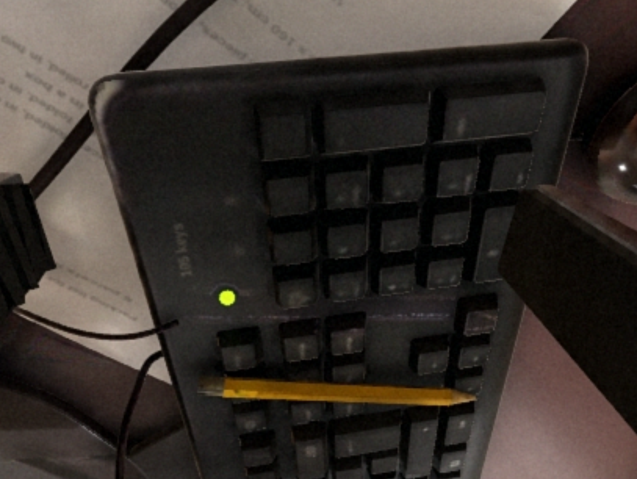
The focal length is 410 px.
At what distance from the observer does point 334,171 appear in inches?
5.23

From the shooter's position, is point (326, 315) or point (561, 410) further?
point (561, 410)

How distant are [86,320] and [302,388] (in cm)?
11.7

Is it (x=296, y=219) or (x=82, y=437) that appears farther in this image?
(x=82, y=437)

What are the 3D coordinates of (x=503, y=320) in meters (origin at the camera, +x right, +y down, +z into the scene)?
(0.082, 0.037, 0.186)

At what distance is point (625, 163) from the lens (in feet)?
0.520

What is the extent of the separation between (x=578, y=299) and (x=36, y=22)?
178 mm

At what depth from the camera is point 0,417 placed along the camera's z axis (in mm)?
216

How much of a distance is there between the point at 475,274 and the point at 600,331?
0.102m

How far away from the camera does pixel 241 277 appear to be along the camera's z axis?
15.2cm

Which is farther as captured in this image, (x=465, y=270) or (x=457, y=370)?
(x=457, y=370)

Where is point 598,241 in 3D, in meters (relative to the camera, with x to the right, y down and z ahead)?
(0.042, 0.001, 0.063)

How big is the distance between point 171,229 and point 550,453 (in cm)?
27.4

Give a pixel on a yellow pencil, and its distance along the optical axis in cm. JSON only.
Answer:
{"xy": [243, 387], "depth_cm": 15.9}

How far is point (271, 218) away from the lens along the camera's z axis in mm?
144

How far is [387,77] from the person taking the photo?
0.130 meters

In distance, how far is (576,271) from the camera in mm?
67

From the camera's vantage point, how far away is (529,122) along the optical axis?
137mm
